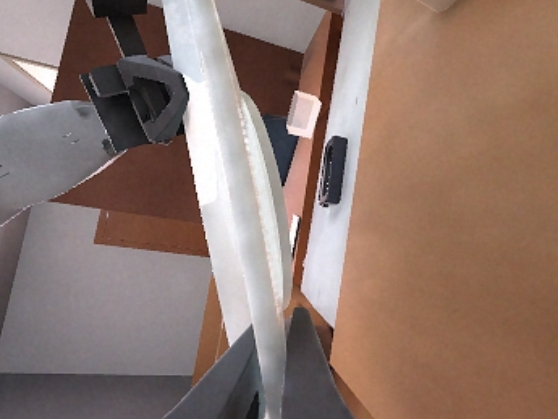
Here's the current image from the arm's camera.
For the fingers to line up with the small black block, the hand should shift 30 mm to the right.
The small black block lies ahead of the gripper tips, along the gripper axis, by 410 mm.
